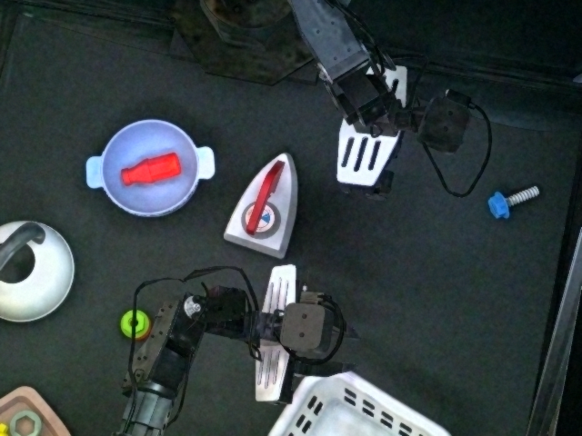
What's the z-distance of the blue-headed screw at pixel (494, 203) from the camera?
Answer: Relative to the camera, the blue-headed screw at pixel (494, 203) sits at a depth of 245 cm.
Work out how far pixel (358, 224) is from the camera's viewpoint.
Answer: Pixel (358, 224) lies at roughly 248 cm from the camera.
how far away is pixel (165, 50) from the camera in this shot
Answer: Pixel (165, 50) has a depth from the camera of 255 cm.
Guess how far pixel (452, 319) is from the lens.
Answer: As far as I can tell, pixel (452, 319) is 245 cm from the camera.
